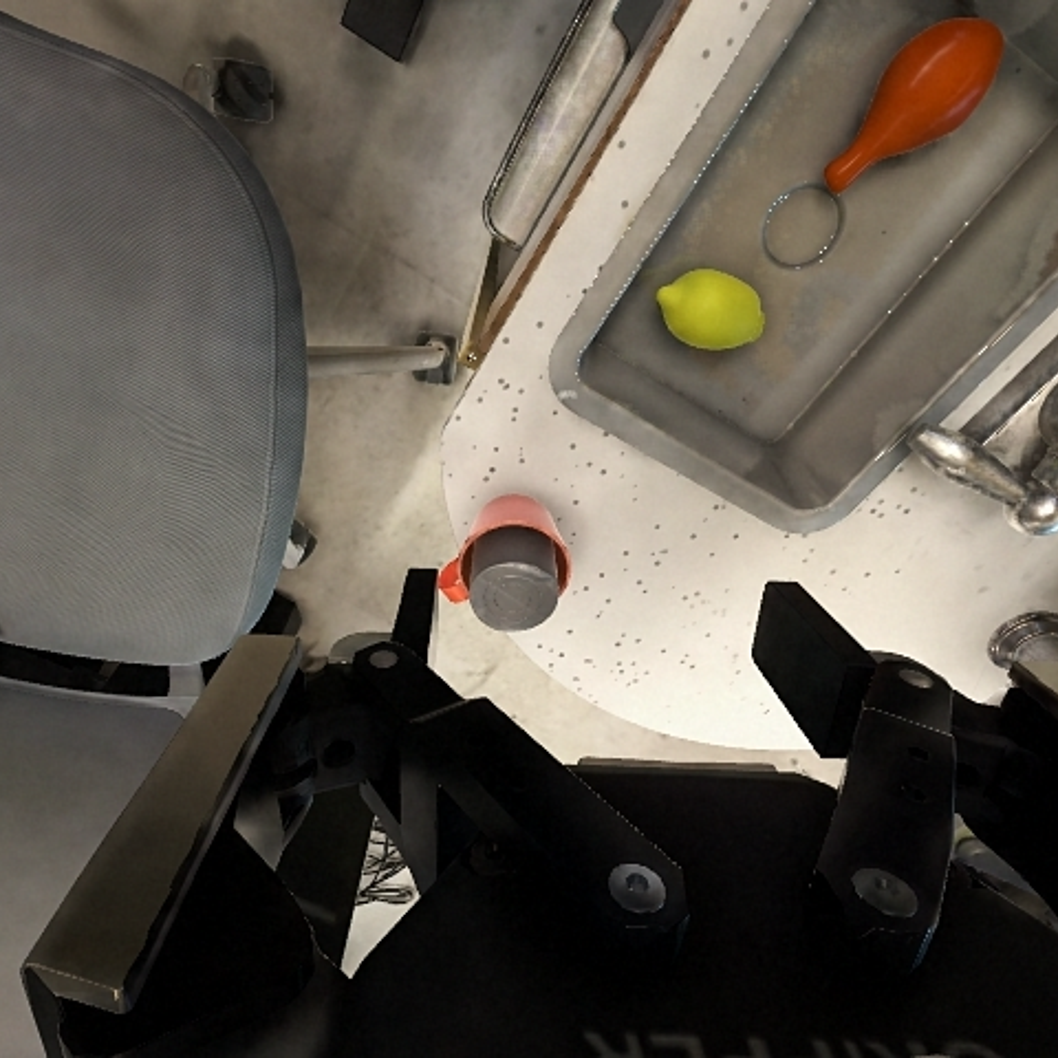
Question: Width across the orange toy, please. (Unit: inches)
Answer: 1.6 in

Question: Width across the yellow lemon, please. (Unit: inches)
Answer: 1.8 in

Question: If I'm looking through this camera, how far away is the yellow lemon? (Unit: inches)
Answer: 13.2 in

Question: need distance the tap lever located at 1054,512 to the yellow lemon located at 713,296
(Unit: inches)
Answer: 7.0 in

